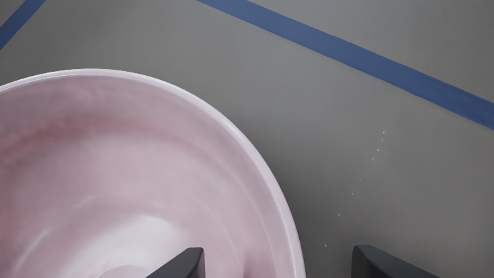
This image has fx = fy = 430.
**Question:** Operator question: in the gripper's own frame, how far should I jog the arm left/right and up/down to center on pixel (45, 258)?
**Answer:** Left: 3.0 in, down: 0.6 in.

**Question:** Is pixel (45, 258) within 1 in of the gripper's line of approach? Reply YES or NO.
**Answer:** NO.

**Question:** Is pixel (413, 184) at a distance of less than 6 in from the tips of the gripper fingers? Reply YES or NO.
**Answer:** YES.

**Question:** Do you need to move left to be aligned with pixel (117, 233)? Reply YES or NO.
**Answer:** YES.

